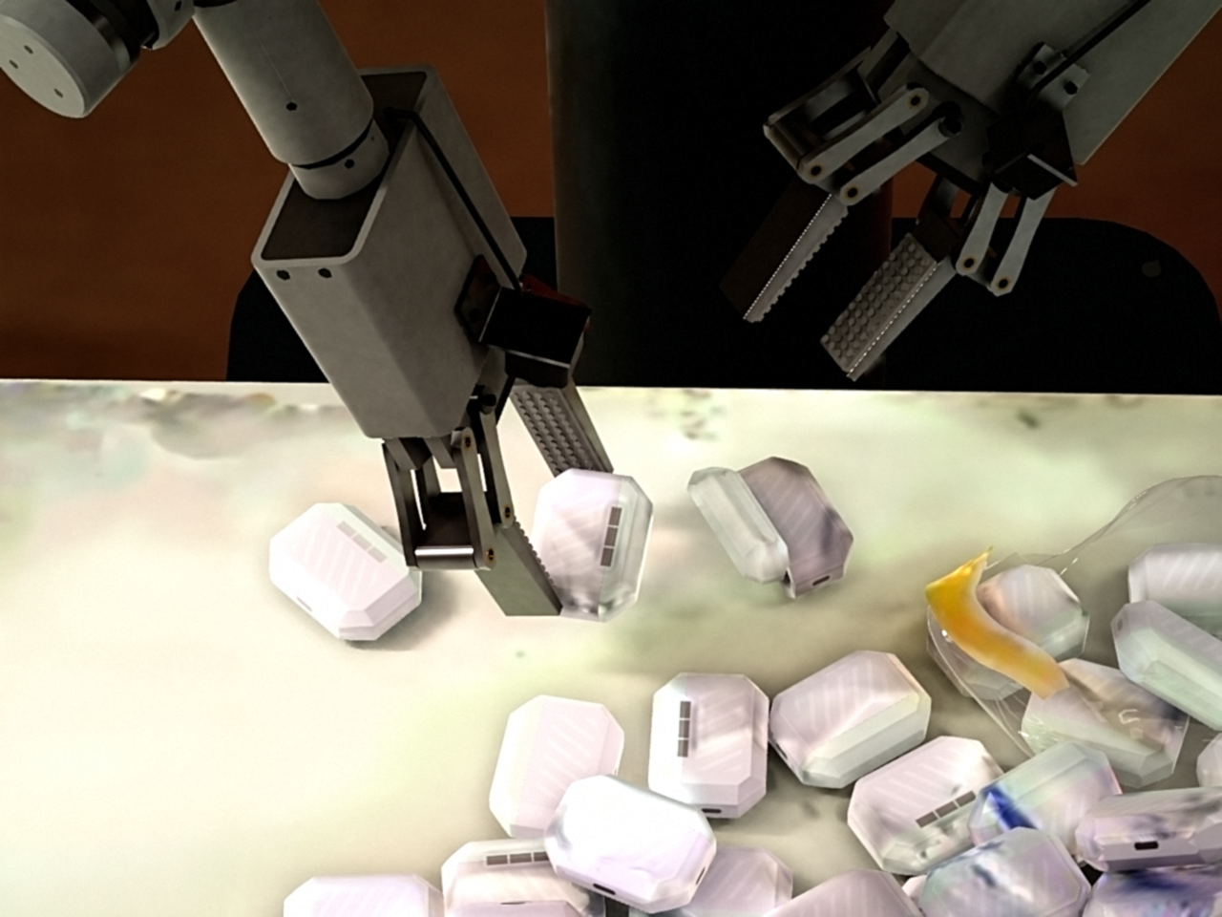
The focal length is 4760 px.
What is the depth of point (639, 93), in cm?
199.8
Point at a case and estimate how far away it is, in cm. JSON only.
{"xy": [1157, 658], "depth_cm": 175.9}
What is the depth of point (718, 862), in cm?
174.3
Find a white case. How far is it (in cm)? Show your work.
Position in the image: (575, 527)
Opposite edges: (574, 618), (602, 471)
Size in the image = √((602 − 574)² + (618 − 471)²) = 150 px
Physical size ≈ 5.9 cm
Distance = focal length × physical size ÷ size in the image = 4760 × 5.9 ÷ 150 = 187.2 cm
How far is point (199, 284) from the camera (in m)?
2.887
